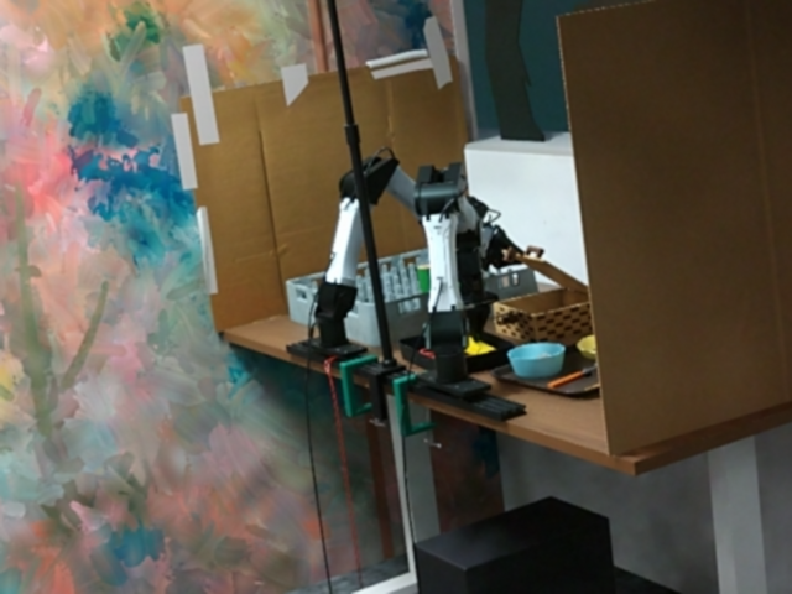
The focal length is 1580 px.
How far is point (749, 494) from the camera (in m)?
3.107
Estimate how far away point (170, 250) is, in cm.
403.4
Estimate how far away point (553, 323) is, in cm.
357.3
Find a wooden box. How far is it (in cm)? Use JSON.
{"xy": [566, 322], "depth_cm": 358.6}
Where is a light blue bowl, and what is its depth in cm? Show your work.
Location: (555, 361)
Edges: (511, 363), (562, 358)
Size in the image = sqrt((562 - 511)^2 + (363 - 358)^2) = 51 px
Actual size: about 10.7 cm
Distance = focal length * actual size / size in the image = 1580 * 10.7 / 51 = 331.5 cm
